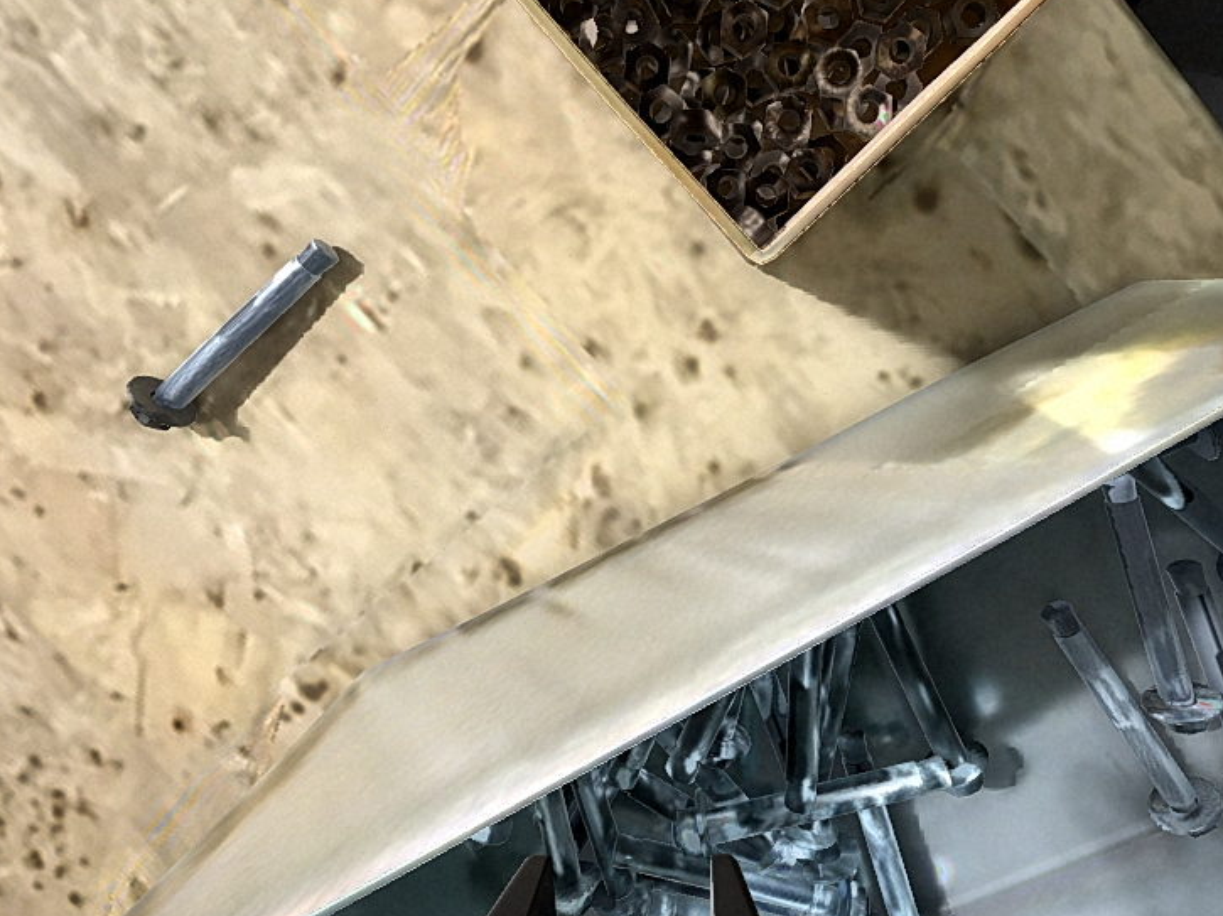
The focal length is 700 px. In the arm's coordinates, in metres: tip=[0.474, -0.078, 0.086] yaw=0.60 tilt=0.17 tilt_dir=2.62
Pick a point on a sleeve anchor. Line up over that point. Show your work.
Sleeve anchor: pixel (743, 822)
Where the gripper would land: (696, 538)
Offset right in the image: about 0.017 m
Offset up in the image: about -0.078 m
Image right, in the arm's axes = (cos(yaw), sin(yaw)) = (cos(0.60), sin(0.60)) = (0.825, 0.565)
Image up, in the arm's axes = (-sin(yaw), cos(yaw)) = (-0.565, 0.825)
Move = offset right * image right + offset up * image up = 0.017 * (0.825, 0.565) + (-0.078) * (-0.565, 0.825) = (0.058, -0.055) m
New position = tip + move = (0.474, -0.078) + (0.058, -0.055) = (0.532, -0.133) m
Distance to move = sqrt(0.058^2 + (-0.055)^2) = 0.080 m
Lined up before the move (within 0.02 m)? 0.080 >= 0.02, so no
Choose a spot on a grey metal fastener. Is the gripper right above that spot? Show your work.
Grey metal fastener: pixel (1166, 768)
Where the gripper would land: (696, 538)
Offset right in the image: about 0.152 m
Offset up in the image: about -0.069 m
Image right, in the arm's axes = (cos(yaw), sin(yaw)) = (cos(0.60), sin(0.60)) = (0.825, 0.565)
Image up, in the arm's axes = (-sin(yaw), cos(yaw)) = (-0.565, 0.825)
Move = offset right * image right + offset up * image up = 0.152 * (0.825, 0.565) + (-0.069) * (-0.565, 0.825) = (0.164, 0.029) m
New position = tip + move = (0.474, -0.078) + (0.164, 0.029) = (0.638, -0.049) m
Distance to move = sqrt(0.164^2 + 0.029^2) = 0.167 m
Lined up (within 0.02 m)? 0.167 >= 0.02, so no
